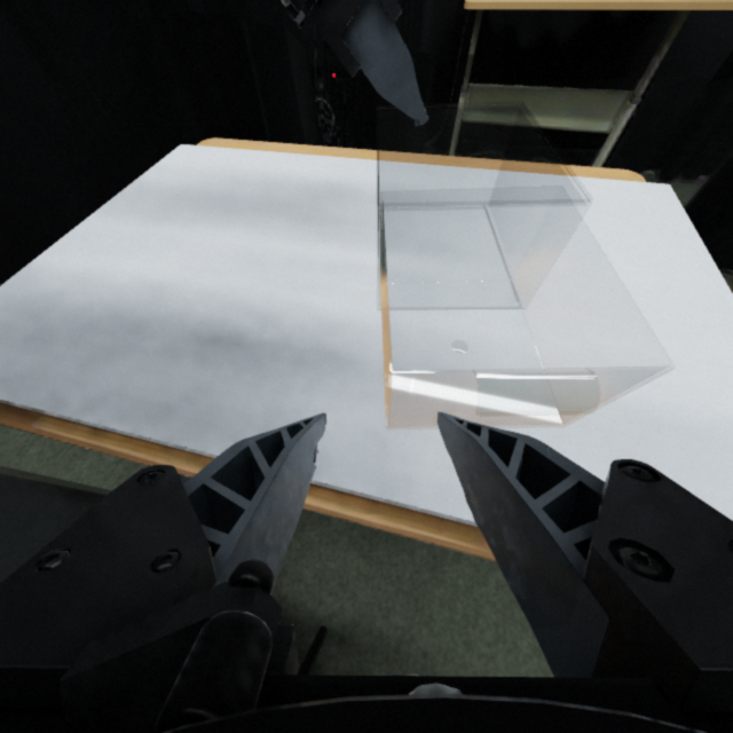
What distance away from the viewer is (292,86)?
4.268 feet

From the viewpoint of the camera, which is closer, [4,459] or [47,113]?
[4,459]

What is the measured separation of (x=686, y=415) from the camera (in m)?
0.237

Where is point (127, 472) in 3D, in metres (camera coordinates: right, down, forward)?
(-0.741, 0.329, 0.904)

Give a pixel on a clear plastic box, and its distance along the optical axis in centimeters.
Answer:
(493, 318), 28.4 centimeters

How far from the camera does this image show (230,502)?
2.31 inches

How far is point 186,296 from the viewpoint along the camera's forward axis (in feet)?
1.072

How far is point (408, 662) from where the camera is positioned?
66.1cm

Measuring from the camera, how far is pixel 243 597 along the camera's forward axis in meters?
0.023

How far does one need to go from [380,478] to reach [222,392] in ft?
0.517

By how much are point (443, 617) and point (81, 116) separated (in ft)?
6.699

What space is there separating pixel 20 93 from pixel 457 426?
171.9cm

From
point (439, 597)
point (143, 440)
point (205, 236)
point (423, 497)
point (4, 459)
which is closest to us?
point (423, 497)

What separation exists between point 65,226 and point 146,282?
144.7cm

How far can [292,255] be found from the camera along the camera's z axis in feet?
1.176

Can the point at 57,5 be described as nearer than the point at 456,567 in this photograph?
No

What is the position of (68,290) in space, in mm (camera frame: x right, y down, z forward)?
(-345, -88, 337)

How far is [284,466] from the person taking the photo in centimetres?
7.1
